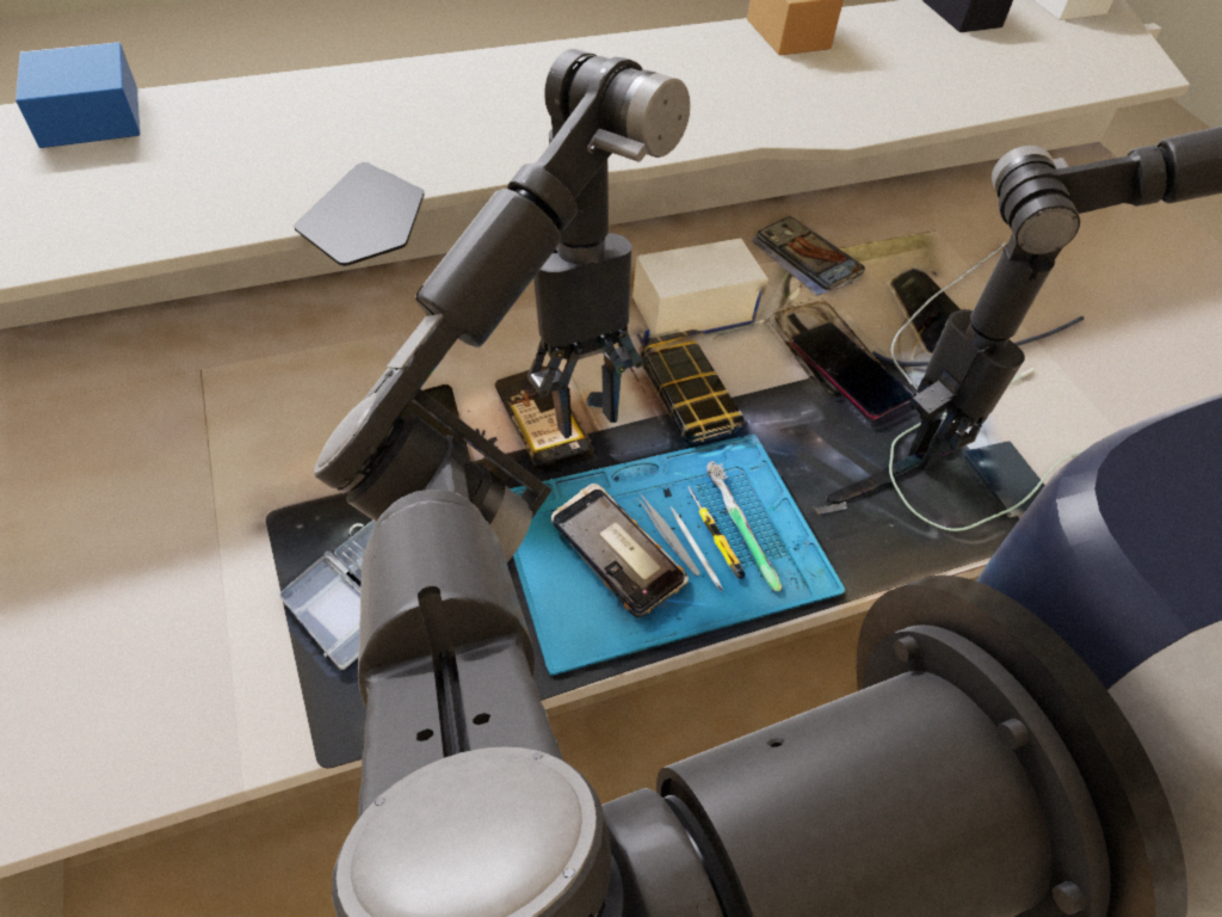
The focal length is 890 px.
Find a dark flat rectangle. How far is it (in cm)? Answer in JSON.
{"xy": [1010, 481], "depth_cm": 107.6}
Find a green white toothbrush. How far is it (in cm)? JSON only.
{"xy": [740, 522], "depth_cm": 100.4}
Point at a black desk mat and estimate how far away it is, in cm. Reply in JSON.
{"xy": [862, 536], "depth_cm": 102.2}
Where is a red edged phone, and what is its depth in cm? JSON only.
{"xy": [845, 376], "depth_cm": 116.1}
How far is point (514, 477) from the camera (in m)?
0.67
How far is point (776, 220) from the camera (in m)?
1.39
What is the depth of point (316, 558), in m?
0.96
